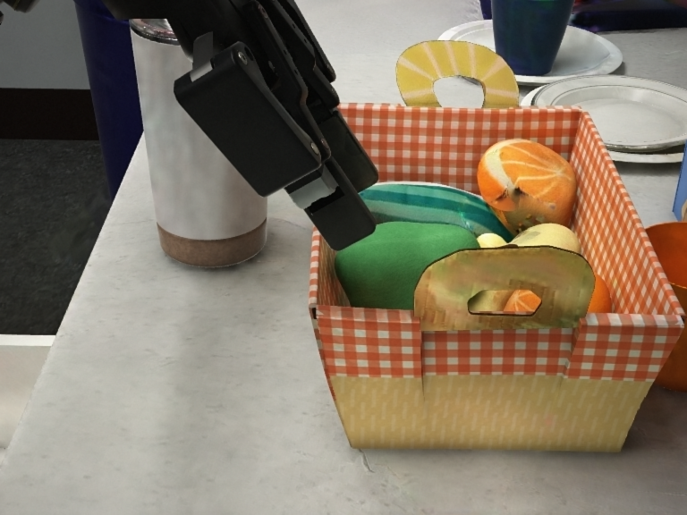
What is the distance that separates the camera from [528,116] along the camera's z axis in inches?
29.24

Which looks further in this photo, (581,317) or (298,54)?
(581,317)

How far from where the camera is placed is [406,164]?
0.753 m

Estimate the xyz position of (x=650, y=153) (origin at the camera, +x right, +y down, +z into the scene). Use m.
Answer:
(0.252, -0.085, 0.915)

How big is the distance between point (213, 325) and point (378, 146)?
6.60 inches

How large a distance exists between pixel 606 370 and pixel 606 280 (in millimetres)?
108

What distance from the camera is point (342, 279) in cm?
60.6

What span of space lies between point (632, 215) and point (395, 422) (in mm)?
176

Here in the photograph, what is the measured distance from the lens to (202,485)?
1.850 feet

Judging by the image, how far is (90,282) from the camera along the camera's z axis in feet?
2.399

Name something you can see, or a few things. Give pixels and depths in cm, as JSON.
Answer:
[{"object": "toy orange", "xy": [523, 173], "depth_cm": 71.2}]

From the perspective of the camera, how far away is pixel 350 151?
505 millimetres

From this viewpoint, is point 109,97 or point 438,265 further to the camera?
point 109,97

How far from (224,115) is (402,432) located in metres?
0.239

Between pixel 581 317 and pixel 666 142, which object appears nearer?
pixel 581 317

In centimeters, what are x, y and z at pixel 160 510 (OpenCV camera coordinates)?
(-9.0, 12.4, 54.8)

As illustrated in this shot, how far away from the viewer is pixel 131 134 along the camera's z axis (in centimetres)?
240.6

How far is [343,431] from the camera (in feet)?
1.976
